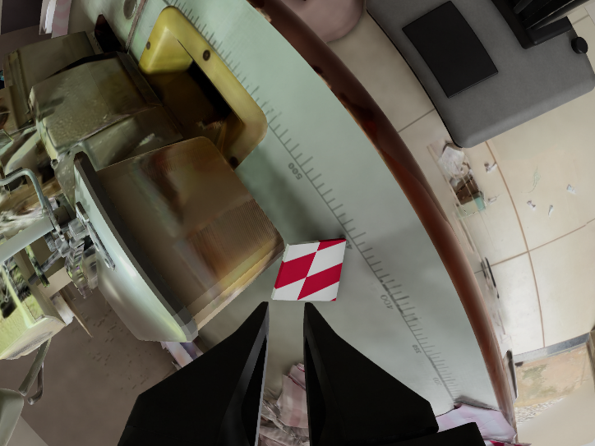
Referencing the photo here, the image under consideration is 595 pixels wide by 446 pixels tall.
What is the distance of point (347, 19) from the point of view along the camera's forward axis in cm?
57.6

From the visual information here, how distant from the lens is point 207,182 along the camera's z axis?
147 millimetres

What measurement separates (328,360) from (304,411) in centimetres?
34.2

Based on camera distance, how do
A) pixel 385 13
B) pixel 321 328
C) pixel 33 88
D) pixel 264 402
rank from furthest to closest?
1. pixel 385 13
2. pixel 264 402
3. pixel 33 88
4. pixel 321 328

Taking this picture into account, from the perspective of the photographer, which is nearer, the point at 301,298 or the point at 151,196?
the point at 151,196

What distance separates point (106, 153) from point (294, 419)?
0.410 meters

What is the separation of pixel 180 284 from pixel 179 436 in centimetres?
9.0

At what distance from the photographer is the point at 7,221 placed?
0.295 feet

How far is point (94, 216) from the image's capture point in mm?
102

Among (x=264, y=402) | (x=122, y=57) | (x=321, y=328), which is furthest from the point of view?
(x=264, y=402)

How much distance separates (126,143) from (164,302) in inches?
4.36

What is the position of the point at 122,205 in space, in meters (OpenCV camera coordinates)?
(-0.085, -0.009, 0.107)

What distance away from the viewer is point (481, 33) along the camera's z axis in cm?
37.1

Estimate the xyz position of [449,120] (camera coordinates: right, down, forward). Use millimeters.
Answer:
(369, -247, 524)

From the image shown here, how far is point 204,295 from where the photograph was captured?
12.0cm

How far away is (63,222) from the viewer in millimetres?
117

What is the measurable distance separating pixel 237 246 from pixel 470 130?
617 mm

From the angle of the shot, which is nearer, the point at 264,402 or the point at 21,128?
the point at 21,128

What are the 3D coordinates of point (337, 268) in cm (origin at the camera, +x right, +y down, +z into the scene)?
(2.4, 2.7, 15.6)

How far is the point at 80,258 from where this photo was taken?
0.424ft

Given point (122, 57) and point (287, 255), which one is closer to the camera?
point (287, 255)

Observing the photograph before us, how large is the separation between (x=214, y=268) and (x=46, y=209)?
0.313 ft

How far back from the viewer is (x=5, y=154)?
9.4 cm
